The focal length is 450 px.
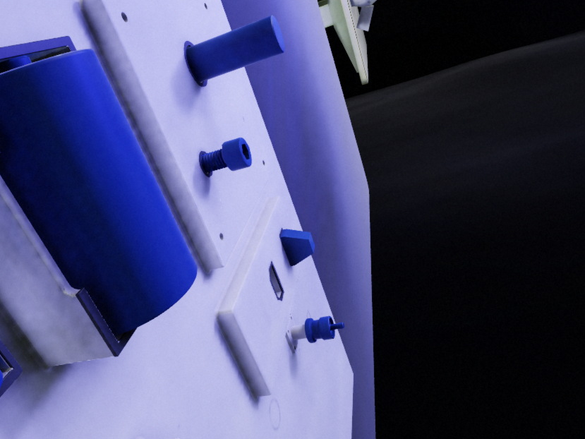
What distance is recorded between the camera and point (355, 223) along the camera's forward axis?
695 millimetres

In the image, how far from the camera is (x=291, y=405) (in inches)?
9.77

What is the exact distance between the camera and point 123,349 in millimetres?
129

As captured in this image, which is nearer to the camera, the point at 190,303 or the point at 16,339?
the point at 16,339

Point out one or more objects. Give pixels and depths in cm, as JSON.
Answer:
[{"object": "large blue cylinder", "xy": [94, 202], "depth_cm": 8.9}]

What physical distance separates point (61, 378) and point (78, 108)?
0.065 meters

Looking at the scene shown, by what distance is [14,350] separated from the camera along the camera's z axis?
9.6cm

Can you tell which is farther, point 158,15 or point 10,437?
point 158,15

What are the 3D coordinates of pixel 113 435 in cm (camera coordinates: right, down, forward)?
(-4.8, 5.8, 11.8)

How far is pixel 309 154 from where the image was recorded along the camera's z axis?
18.76 inches

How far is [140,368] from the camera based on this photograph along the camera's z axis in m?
0.134

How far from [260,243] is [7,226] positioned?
0.502ft

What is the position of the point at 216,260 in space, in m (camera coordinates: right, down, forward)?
(-0.031, 0.017, 0.184)

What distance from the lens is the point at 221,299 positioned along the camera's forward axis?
0.636ft

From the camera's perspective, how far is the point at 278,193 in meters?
0.313

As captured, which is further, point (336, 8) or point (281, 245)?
point (336, 8)

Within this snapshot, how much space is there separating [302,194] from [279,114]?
7.4cm
